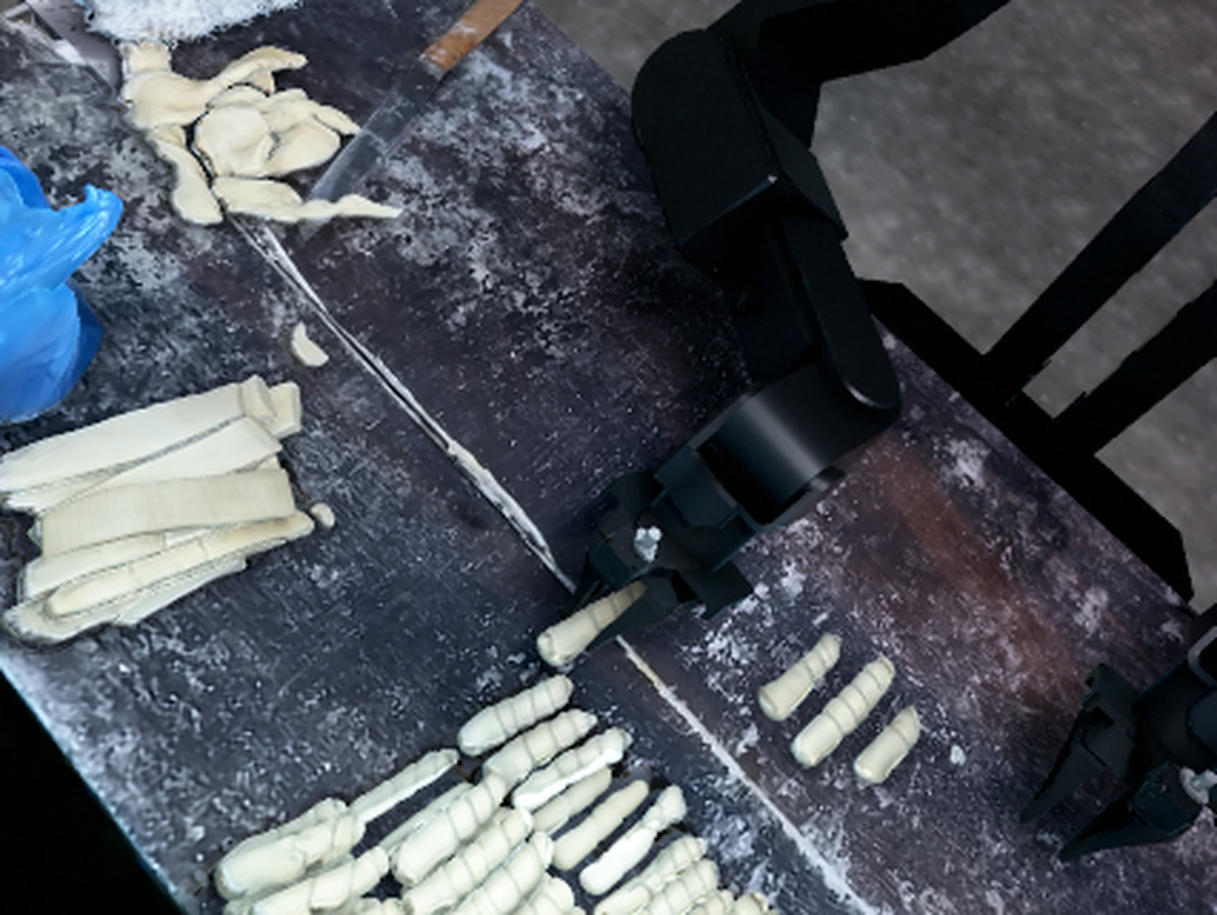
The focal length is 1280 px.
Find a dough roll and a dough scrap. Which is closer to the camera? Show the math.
Dough roll: pixel (635, 844), depth ≈ 82.7 cm
Dough scrap: pixel (298, 150), depth ≈ 103.8 cm
Comparison: 82.7 < 103.8
Answer: dough roll
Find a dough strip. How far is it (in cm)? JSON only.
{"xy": [41, 467], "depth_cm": 87.8}
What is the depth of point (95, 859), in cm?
154.5
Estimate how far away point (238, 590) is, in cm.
88.4
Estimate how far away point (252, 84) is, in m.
1.08
